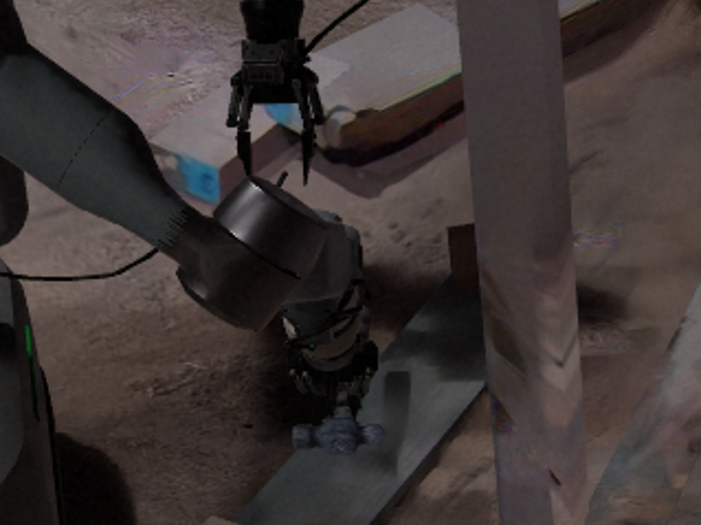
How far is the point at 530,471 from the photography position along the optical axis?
264.3 centimetres

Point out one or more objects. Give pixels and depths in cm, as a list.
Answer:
- grey table leg (499,51): 239.8 cm
- ball peen hammer (346,436): 295.6 cm

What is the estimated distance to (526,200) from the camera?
247.6 centimetres

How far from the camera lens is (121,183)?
7.759 feet

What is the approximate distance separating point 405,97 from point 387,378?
0.552 meters

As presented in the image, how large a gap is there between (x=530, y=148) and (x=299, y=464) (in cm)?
71.9

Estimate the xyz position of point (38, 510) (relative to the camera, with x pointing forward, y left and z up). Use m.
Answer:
(2.732, 0.296, -0.235)

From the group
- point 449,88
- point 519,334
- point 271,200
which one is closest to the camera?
point 271,200

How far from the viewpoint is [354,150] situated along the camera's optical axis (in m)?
3.560

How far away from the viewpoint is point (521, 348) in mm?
2566

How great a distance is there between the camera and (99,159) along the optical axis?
2367 mm

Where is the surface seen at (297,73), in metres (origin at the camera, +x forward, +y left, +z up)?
(3.098, 0.056, 0.201)

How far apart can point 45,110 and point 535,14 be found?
40.8 centimetres

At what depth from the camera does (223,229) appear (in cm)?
236.8

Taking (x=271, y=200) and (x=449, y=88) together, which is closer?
(x=271, y=200)

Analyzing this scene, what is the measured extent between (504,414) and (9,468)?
1.545 ft

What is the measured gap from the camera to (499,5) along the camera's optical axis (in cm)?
237.3
